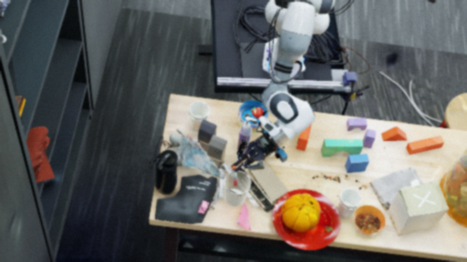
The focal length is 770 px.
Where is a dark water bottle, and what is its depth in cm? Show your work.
Location: (169, 174)
Opposite edges: (156, 173), (176, 174)
Apparent size = √((176 − 156)² + (174 − 173)²) = 20 px
Real size ≈ 7.5 cm
Depth = focal length × real size ÷ apparent size = 770 × 7.5 ÷ 20 = 288.8 cm
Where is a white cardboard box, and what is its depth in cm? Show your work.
Location: (424, 200)
Opposite edges: (389, 217), (443, 195)
Apparent size = √((443 − 389)² + (217 − 195)²) = 58 px
Real size ≈ 22.5 cm
Depth = focal length × real size ÷ apparent size = 770 × 22.5 ÷ 58 = 298.7 cm
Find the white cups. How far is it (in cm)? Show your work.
Location: (197, 111)
Opposite edges: (189, 110), (209, 110)
Apparent size = 209 − 189 = 20 px
Real size ≈ 7.9 cm
Depth = focal length × real size ÷ apparent size = 770 × 7.9 ÷ 20 = 304.1 cm
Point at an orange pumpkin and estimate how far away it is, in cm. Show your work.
Location: (296, 210)
Opposite edges: (280, 212), (320, 212)
Apparent size = 320 − 280 = 40 px
Real size ≈ 14.2 cm
Depth = focal length × real size ÷ apparent size = 770 × 14.2 ÷ 40 = 273.4 cm
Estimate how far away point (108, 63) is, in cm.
445.9
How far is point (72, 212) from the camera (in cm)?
390.0
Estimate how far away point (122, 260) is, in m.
3.776
